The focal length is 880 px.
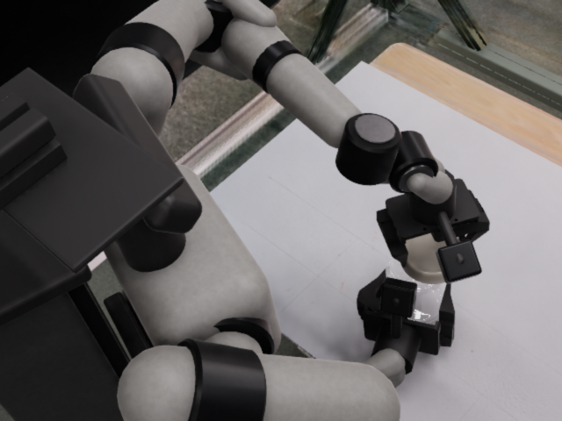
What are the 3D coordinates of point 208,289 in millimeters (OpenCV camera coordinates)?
(-63, 69, 764)

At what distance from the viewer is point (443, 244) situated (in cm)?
117.3

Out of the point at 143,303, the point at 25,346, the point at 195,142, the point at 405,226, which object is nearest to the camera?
the point at 25,346

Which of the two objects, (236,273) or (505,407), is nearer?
(236,273)

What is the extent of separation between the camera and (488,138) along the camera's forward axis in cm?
145.4

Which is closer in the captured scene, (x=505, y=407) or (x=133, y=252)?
(x=133, y=252)

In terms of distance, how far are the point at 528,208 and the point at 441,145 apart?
18.5 centimetres

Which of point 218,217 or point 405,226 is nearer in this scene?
point 218,217

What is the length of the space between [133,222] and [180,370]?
209 mm

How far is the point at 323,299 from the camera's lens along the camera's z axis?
4.285 feet

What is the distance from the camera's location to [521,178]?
4.576 feet

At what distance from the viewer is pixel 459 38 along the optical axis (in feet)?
8.138

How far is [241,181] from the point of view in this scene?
4.817 ft

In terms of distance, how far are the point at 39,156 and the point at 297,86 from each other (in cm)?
49.9

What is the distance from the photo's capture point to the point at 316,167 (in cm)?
146.6

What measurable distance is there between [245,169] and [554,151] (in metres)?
0.506

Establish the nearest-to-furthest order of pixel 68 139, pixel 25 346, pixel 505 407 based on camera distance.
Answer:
pixel 68 139, pixel 25 346, pixel 505 407

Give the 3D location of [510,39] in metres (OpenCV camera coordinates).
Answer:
(0.655, -0.490, 2.537)

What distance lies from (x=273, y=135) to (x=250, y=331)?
5.525 feet

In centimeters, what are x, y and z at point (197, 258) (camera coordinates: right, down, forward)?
(-7.5, 4.3, 78.6)

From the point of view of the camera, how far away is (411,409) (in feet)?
3.879

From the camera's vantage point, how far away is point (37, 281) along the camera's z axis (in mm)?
693

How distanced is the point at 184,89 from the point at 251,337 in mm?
1888
